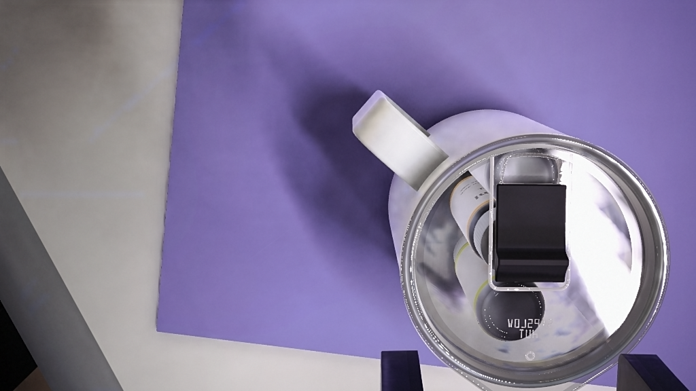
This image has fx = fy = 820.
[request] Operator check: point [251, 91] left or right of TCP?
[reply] left
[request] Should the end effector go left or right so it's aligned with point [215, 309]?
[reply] left
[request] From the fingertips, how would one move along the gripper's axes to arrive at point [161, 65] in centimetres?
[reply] 11.6 to the left, then 5.6 up, then 20.3 forward
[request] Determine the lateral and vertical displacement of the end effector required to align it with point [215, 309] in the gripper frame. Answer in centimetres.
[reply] 9.5 to the left, then 5.3 down
